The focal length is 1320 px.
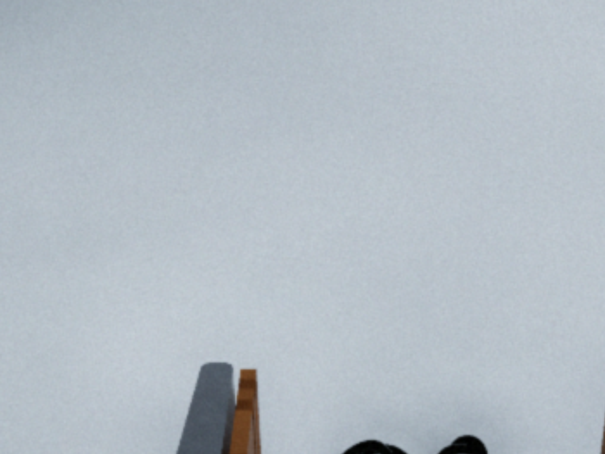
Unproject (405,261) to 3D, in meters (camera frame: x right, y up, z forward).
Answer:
(0.017, -0.006, 0.217)

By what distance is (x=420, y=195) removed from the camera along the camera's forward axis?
0.22 meters

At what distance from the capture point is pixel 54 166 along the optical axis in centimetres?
22.0

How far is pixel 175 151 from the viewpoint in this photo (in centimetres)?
21.9

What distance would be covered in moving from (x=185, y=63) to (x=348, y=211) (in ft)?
0.12

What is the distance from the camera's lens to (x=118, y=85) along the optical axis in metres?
0.22

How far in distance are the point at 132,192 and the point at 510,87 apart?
6.5 centimetres

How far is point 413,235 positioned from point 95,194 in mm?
53

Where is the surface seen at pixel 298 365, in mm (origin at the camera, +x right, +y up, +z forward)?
(-1, -23, 217)

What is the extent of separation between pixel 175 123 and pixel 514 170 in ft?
0.18

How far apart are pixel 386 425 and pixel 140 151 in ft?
0.20

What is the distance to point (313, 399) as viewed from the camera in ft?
0.71

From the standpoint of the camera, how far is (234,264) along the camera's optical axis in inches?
8.60

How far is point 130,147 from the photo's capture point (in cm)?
22.0

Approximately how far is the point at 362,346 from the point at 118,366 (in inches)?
1.59

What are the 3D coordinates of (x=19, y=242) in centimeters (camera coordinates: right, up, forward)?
(-4.7, -0.3, 22.0)

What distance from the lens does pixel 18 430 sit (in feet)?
0.72

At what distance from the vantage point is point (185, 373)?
21.8 centimetres
